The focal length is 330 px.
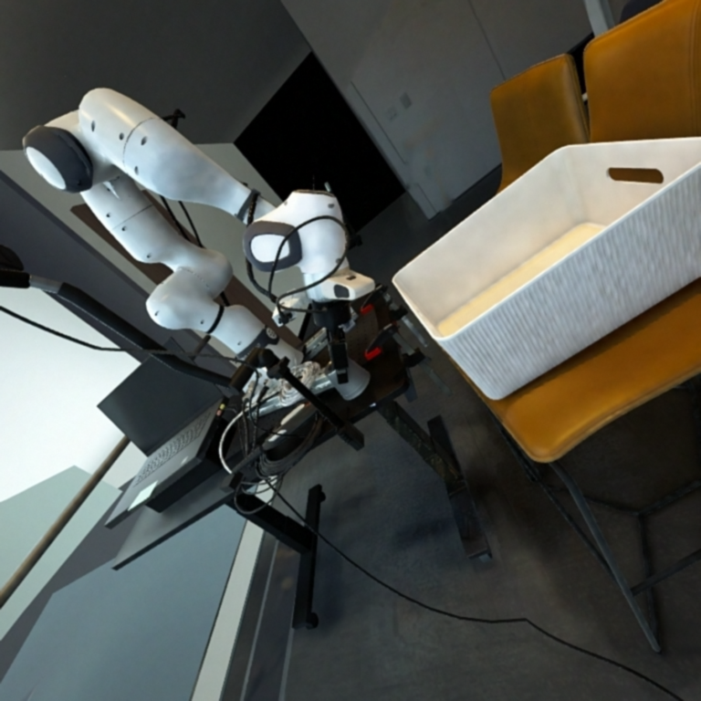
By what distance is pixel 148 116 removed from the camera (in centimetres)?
53.6

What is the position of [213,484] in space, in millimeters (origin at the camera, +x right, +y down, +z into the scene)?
(-377, 367, 914)

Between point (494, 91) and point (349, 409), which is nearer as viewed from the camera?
point (349, 409)

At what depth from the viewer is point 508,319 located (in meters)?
0.432

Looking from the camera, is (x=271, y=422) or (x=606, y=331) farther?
(x=271, y=422)

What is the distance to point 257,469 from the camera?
2.598 feet

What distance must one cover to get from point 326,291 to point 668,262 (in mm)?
471

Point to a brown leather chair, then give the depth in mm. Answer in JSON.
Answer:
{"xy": [586, 386], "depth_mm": 429}

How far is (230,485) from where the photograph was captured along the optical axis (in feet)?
2.619

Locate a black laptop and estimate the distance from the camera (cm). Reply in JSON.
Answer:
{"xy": [160, 420], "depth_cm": 110.0}

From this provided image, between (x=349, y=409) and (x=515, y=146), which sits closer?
(x=349, y=409)

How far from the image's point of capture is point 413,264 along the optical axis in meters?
0.673

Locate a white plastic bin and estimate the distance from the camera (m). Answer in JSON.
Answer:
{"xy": [506, 264], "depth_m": 0.691}

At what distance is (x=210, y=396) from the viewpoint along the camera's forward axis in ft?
3.451

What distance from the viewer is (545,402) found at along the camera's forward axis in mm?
452

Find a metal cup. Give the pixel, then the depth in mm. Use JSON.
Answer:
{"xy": [357, 373], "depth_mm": 679}

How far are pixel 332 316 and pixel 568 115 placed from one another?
0.618 meters

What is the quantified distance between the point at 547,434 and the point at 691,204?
31.2cm

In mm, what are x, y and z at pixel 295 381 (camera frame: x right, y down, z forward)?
(-102, 56, 616)

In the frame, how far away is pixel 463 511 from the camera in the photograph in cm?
107.4

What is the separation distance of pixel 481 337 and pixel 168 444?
3.455ft
